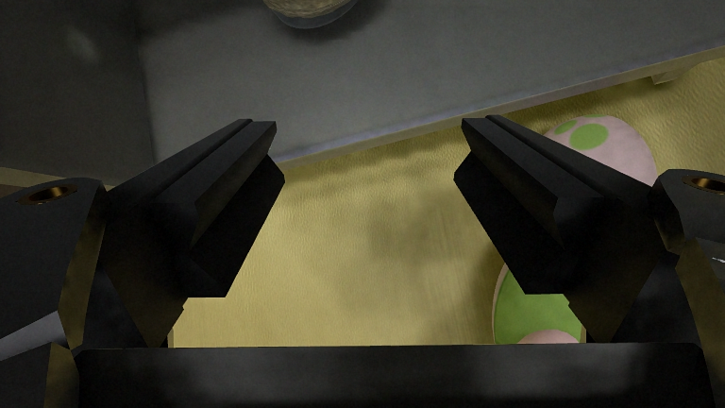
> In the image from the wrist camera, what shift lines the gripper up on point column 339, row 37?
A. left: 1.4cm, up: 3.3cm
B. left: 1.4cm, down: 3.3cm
A
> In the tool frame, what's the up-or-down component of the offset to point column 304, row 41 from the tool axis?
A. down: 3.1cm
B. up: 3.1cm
B
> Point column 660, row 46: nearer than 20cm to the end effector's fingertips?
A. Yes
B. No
A
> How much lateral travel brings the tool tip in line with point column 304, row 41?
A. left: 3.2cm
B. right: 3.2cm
A
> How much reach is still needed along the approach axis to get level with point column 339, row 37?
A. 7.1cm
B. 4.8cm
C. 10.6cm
A
